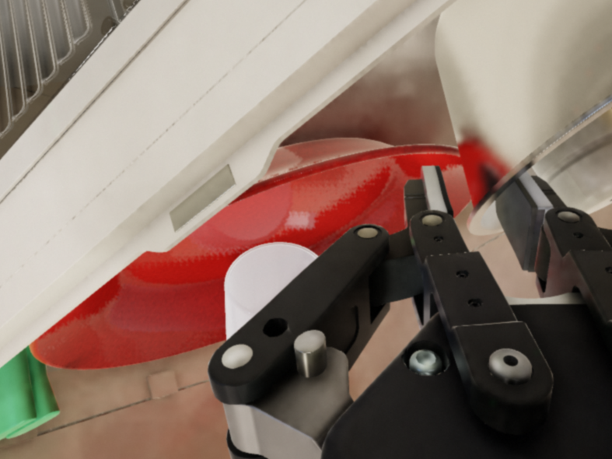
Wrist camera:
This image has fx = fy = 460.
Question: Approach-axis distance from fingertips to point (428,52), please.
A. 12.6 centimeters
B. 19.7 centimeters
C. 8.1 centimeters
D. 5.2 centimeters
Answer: D.

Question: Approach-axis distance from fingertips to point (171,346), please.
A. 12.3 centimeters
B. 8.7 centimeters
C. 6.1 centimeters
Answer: B.

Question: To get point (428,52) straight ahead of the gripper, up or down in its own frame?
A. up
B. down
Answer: A.

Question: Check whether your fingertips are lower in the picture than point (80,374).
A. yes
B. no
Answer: B.

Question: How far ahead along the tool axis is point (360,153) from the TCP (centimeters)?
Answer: 0.7 centimeters.

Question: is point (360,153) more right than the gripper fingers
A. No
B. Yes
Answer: A.

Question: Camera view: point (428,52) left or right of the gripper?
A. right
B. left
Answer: B.

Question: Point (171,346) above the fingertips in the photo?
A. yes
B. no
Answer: B.

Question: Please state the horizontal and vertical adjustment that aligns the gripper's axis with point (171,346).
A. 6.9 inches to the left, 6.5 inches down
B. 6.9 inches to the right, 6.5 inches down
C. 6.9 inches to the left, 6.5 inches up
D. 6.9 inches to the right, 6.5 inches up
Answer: A.

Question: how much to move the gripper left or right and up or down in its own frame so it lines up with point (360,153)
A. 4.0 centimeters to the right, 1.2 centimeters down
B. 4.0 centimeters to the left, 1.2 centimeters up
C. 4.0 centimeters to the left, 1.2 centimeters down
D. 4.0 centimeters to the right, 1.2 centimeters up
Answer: B.

